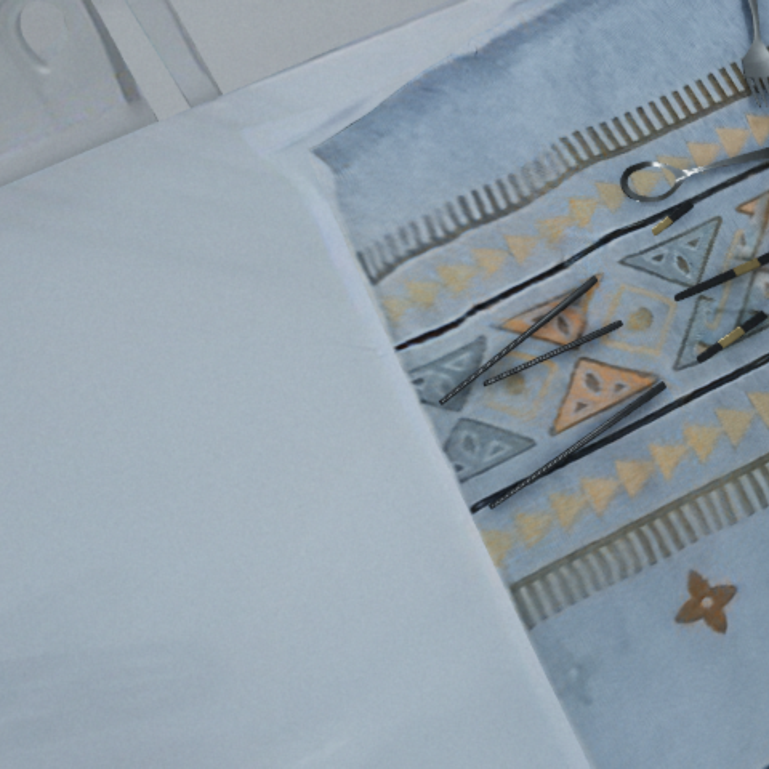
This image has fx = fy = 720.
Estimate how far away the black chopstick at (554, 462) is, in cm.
50.8
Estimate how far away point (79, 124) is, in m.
0.647
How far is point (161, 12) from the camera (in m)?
0.602
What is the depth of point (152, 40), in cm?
61.6
